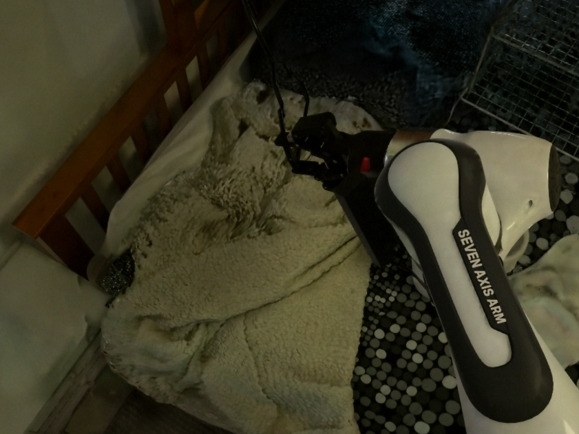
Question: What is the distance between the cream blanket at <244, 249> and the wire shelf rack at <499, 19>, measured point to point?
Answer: About 71.3 cm.

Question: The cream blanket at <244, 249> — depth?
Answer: Depth: 117.8 cm.

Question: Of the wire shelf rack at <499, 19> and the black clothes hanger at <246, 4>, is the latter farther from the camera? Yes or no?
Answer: no

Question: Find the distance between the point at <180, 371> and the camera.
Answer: It's roughly 123.8 cm from the lens.

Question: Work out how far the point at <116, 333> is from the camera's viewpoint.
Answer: Depth: 122.1 cm.

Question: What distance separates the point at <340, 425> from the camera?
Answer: 116.5 cm.

